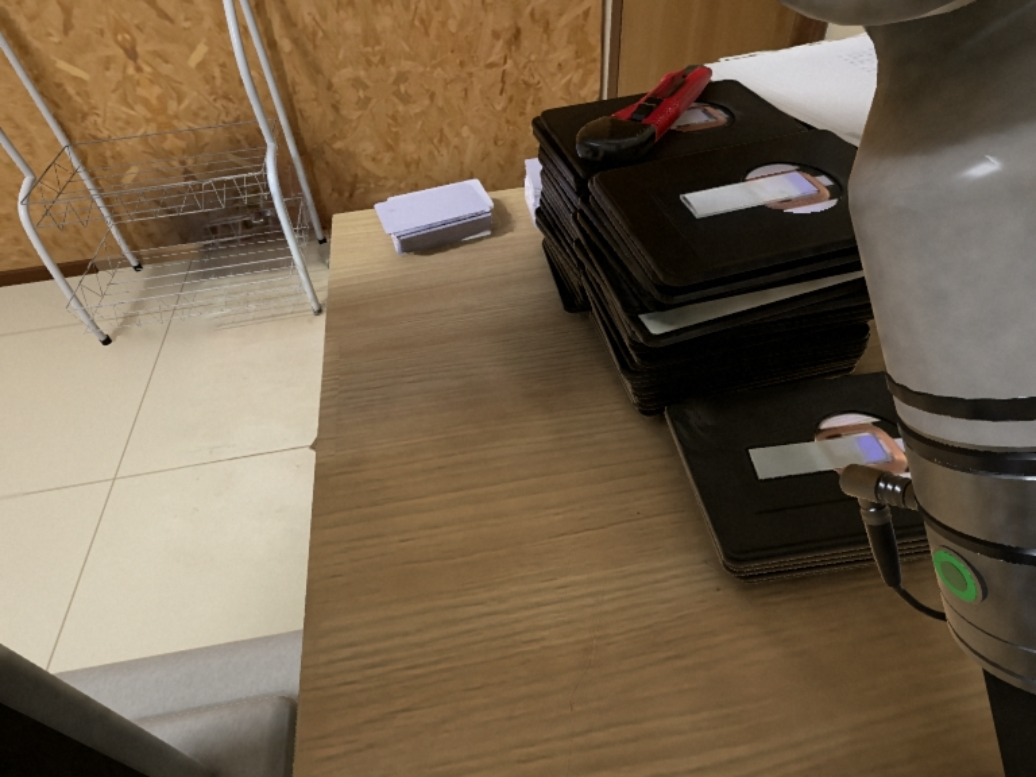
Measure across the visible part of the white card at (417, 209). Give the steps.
Real span ≈ 8.5 cm
Edge pixels: (380, 219), (474, 196)
Apparent span = √((474 - 380)² + (219 - 196)²) = 97 px
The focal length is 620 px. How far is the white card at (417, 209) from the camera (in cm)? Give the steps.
Depth = focal length · real span / apparent span = 620 · 8.5 / 97 = 54.3 cm
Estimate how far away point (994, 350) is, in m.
0.124
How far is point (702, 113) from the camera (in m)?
0.417
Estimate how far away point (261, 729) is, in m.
0.651
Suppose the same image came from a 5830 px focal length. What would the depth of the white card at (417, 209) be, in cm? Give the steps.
Depth = focal length · real span / apparent span = 5830 · 8.5 / 97 = 510.9 cm
